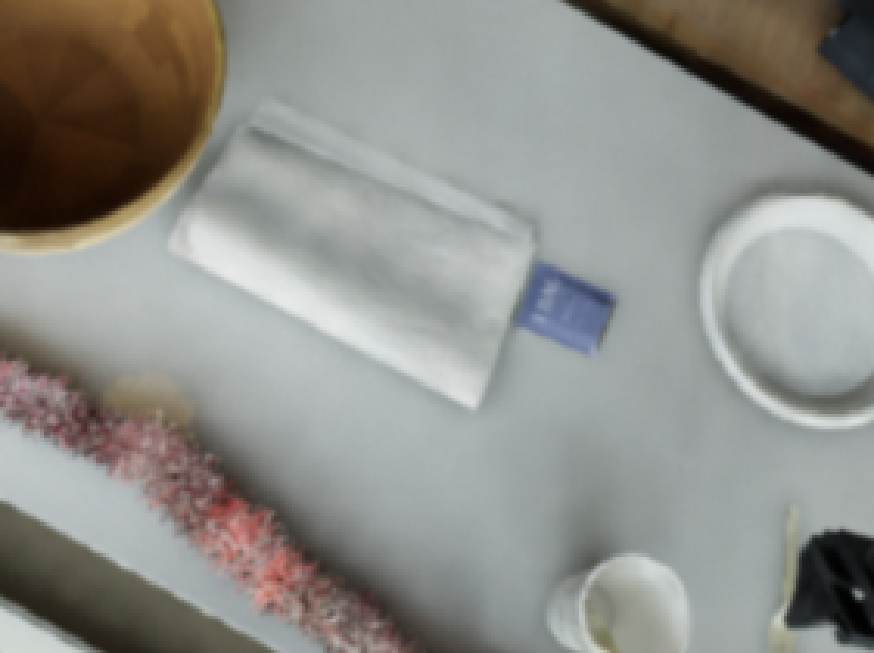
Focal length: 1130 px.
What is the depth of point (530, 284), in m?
1.018
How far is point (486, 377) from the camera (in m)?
0.969
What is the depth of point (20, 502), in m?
0.912
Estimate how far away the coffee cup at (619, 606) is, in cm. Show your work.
Physical size: about 10.4 cm
Endpoints: (566, 578), (687, 642)
Apparent size = sqrt((687 - 566)^2 + (642 - 578)^2) = 137 px
Depth = focal length * physical size / apparent size = 1130 * 10.4 / 137 = 85.8 cm
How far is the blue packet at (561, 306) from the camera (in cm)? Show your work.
Physical size: about 7.7 cm
Endpoints: (526, 291), (605, 326)
Apparent size = sqrt((605 - 526)^2 + (326 - 291)^2) = 86 px
Depth = focal length * physical size / apparent size = 1130 * 7.7 / 86 = 101.2 cm
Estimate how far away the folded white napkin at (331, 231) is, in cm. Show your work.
Physical size: about 29.1 cm
Endpoints: (211, 171), (509, 320)
Apparent size = sqrt((509 - 211)^2 + (320 - 171)^2) = 333 px
Depth = focal length * physical size / apparent size = 1130 * 29.1 / 333 = 98.7 cm
